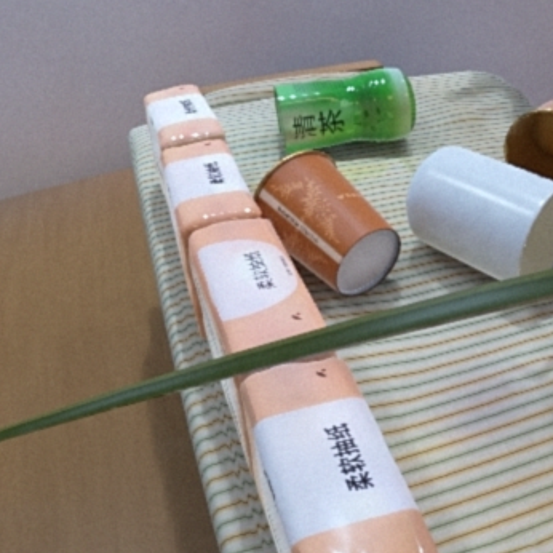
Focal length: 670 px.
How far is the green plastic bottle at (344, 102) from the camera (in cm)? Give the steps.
Actual size ≈ 5.9 cm
Edges: (341, 78), (349, 142)
Apparent size = sqrt((349 - 341)^2 + (142 - 78)^2) = 64 px
Distance from the camera = focal length * actual size / apparent size = 670 * 5.9 / 64 = 61.8 cm
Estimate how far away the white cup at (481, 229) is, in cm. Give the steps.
Actual size ≈ 7.3 cm
Edges: (468, 265), (506, 163)
Apparent size = sqrt((506 - 468)^2 + (265 - 163)^2) = 109 px
Distance from the camera = focal length * actual size / apparent size = 670 * 7.3 / 109 = 44.9 cm
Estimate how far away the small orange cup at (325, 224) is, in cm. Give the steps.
Actual size ≈ 10.6 cm
Edges: (274, 166), (379, 284)
Apparent size = sqrt((379 - 274)^2 + (284 - 166)^2) = 158 px
Distance from the camera = focal length * actual size / apparent size = 670 * 10.6 / 158 = 44.9 cm
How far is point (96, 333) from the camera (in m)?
0.893
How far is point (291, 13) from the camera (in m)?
1.167
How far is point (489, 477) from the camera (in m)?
0.326
